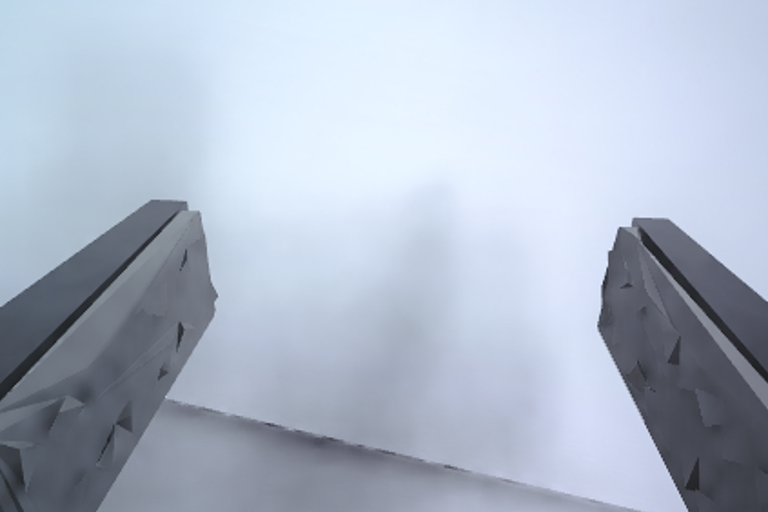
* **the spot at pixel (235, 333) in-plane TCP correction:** 4.1 centimetres left, then 4.0 centimetres down
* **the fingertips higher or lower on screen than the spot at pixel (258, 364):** higher
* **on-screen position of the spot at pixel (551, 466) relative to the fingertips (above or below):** below
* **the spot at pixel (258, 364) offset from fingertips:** 3.5 centimetres left, then 4.6 centimetres down, then 4.0 centimetres forward
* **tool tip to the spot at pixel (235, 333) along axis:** 4.3 centimetres
